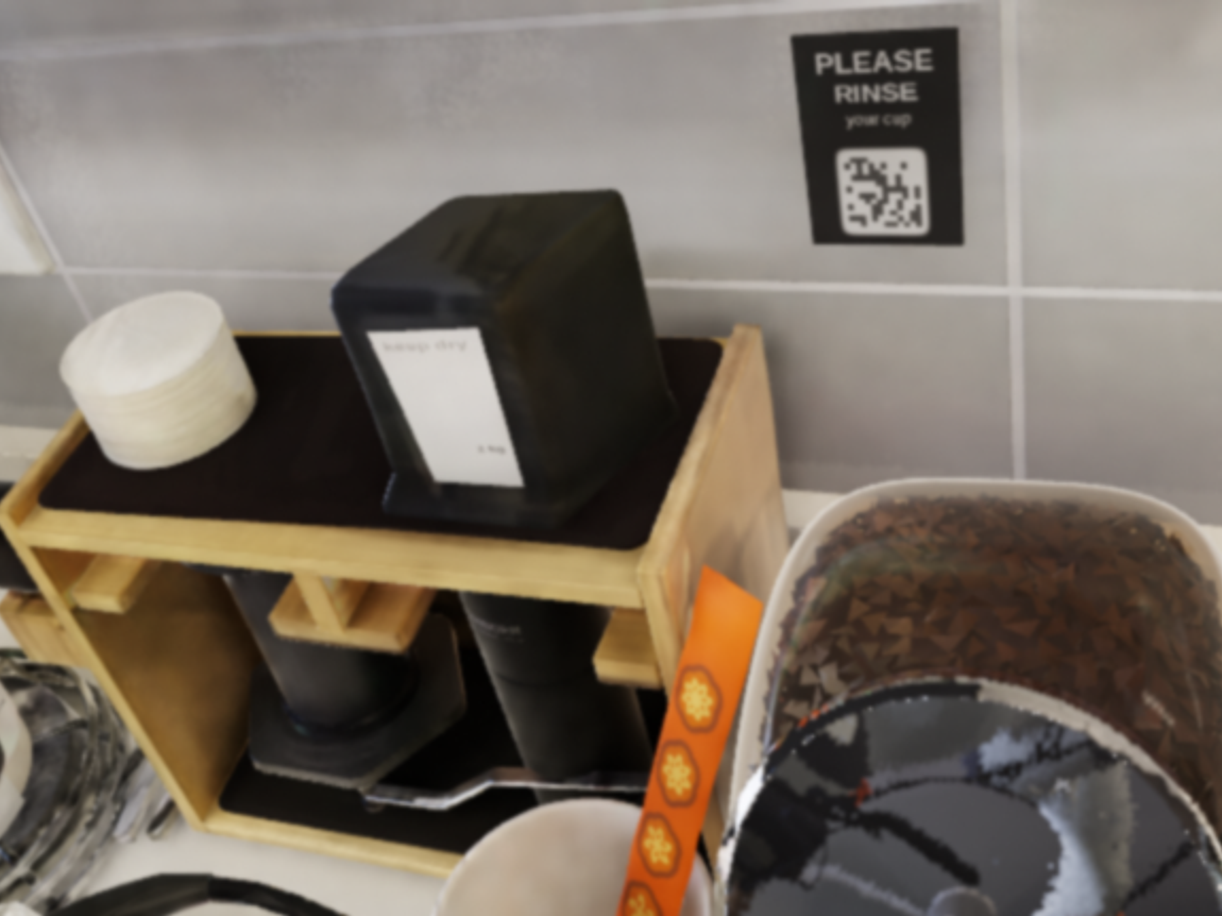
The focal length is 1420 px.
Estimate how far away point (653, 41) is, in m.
0.45
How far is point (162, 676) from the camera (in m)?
0.59
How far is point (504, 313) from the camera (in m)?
0.40
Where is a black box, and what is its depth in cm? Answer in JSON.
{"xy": [472, 389], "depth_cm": 42.0}
